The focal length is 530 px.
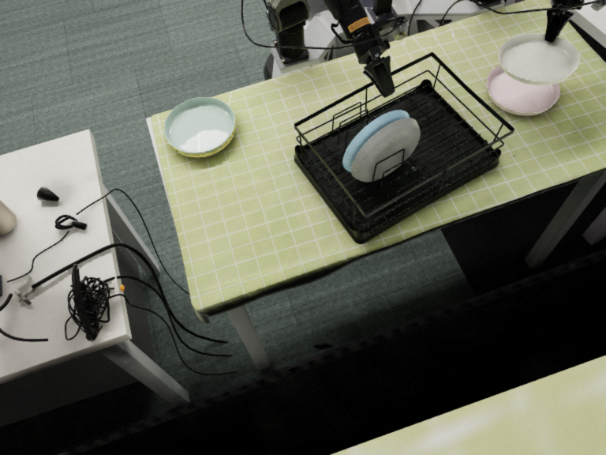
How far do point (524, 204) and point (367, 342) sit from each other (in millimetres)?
855

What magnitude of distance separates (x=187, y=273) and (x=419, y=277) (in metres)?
1.034

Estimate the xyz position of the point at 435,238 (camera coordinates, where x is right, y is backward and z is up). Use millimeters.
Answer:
(509, -2022, -41)

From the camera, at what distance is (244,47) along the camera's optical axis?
2.597 meters

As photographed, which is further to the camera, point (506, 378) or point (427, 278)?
point (427, 278)

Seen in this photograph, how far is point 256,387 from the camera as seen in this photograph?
1.781 m

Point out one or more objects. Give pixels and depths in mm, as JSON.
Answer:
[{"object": "black dish rack", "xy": [300, 122], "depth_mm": 1212}, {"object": "gray plate", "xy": [364, 161], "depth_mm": 1123}, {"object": "white plate", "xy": [532, 68], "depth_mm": 1269}, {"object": "pale green plate", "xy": [203, 118], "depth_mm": 1380}]

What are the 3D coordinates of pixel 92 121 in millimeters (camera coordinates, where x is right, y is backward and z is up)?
(-964, -2420, 486)

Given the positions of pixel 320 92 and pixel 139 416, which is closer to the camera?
pixel 320 92

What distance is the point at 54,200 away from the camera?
4.208ft

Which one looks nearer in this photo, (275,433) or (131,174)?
(275,433)

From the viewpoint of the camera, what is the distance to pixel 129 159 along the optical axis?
229.9 cm

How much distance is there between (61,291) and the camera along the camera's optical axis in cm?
117.7

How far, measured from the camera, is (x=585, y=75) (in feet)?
4.568

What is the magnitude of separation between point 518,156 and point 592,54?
420 millimetres

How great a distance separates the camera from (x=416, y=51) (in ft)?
4.829

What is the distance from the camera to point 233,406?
176.1 centimetres

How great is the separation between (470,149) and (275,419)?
3.470ft
